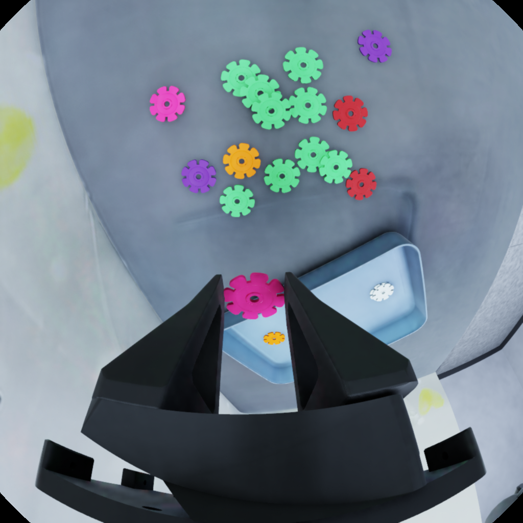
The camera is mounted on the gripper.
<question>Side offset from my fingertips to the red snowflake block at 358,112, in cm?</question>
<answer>9.1 cm right</answer>
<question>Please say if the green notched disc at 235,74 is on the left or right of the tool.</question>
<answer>left</answer>
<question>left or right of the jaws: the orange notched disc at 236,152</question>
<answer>left</answer>
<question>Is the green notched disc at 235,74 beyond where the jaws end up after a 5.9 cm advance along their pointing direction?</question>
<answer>yes</answer>
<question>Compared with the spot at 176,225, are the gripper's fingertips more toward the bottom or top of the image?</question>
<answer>bottom</answer>
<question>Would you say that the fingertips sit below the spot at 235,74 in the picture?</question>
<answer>yes</answer>
